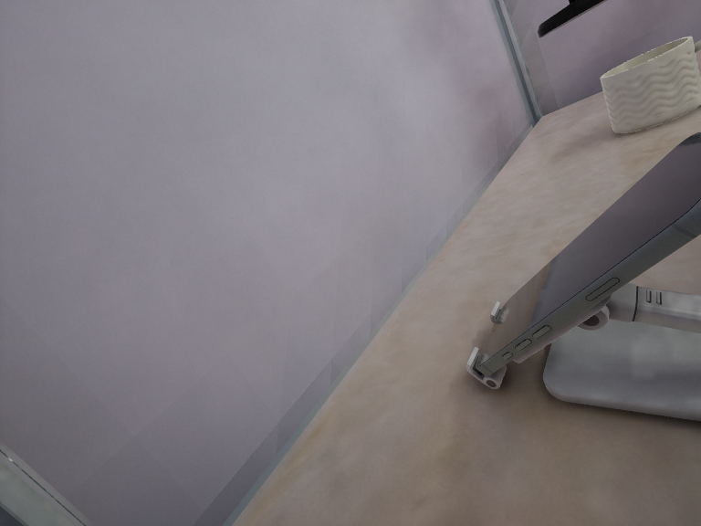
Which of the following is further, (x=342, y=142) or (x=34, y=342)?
(x=342, y=142)

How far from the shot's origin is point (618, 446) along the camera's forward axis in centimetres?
14.8

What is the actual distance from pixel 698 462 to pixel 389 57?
0.544 m

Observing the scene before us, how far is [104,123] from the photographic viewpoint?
0.234 metres

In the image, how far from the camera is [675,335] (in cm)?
17.2

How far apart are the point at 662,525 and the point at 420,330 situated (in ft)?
0.633

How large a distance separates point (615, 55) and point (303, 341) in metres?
1.047

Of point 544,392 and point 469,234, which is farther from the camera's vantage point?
point 469,234

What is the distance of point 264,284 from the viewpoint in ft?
0.991

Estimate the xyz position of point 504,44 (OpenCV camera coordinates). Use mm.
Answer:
(423, -601, 909)

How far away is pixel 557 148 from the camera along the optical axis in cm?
58.2

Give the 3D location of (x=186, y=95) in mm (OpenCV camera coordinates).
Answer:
(-138, -141, 278)

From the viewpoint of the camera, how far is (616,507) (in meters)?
0.131

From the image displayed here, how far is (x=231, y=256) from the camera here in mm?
285

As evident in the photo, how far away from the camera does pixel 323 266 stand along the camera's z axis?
35.3 centimetres

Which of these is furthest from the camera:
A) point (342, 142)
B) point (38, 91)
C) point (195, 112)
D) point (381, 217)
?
point (381, 217)

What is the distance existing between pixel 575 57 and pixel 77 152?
3.624 feet
